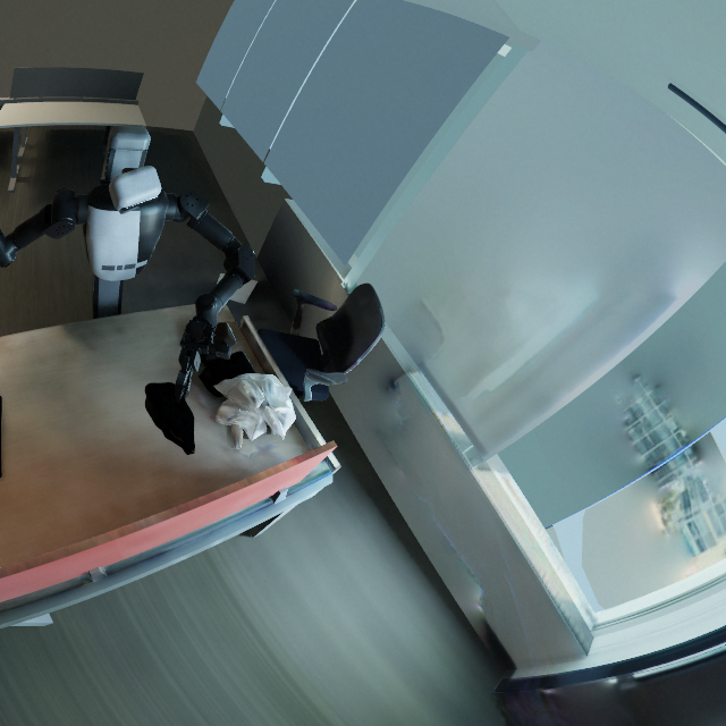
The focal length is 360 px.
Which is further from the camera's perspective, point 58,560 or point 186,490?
point 186,490

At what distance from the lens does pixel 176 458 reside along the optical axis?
114.4 centimetres

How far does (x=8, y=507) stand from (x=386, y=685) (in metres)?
2.040

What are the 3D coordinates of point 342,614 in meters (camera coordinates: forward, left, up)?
(1.721, 0.119, -1.421)

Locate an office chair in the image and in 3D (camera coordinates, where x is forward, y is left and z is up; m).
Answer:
(356, 335), at (1.892, 0.032, 0.145)

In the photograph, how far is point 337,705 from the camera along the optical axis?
1.324 metres

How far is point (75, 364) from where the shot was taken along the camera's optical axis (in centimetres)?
110.4

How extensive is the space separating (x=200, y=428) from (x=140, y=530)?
2.160ft

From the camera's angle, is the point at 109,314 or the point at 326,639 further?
the point at 326,639

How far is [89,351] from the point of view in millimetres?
1171

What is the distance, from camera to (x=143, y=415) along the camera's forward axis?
3.826ft

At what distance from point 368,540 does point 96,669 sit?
1.758 m

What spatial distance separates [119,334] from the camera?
1.299 metres

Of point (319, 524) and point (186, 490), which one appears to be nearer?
point (186, 490)

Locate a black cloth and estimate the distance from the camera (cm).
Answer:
[165, 401], 99.3 cm

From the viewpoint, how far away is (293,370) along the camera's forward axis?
6.440ft

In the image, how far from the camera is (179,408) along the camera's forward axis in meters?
1.005

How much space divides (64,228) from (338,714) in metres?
2.463

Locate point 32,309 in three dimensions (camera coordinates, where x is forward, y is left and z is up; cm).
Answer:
(174.1, 225.5, 36.8)
